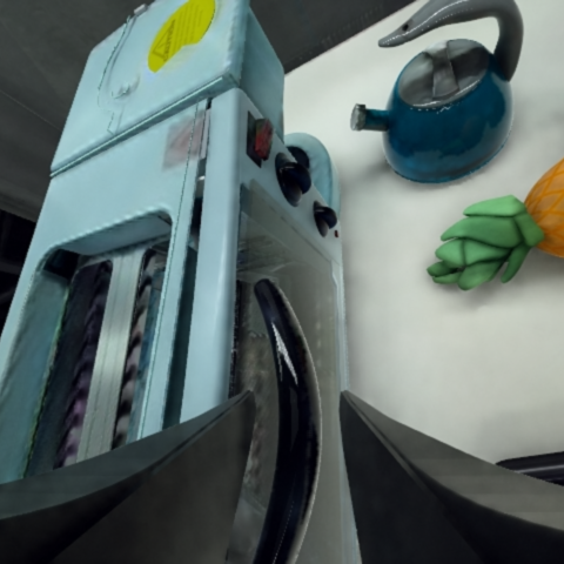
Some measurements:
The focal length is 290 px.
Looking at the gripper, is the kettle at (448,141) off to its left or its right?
right
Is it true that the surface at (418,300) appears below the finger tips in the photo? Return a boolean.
False
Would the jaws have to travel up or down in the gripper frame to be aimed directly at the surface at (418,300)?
down
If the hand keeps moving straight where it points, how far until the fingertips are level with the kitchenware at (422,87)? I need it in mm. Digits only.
237
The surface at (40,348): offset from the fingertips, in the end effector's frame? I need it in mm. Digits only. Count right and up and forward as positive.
[-174, -46, +74]
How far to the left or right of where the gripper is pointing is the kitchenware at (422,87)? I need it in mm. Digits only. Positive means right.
+105
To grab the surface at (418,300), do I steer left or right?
right
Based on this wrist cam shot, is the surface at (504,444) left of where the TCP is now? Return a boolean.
False
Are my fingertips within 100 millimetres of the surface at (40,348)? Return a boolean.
False
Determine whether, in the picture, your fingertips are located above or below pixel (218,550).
Above
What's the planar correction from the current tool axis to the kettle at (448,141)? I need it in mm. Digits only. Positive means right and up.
[+131, +66]
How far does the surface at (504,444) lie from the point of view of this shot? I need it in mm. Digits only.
221
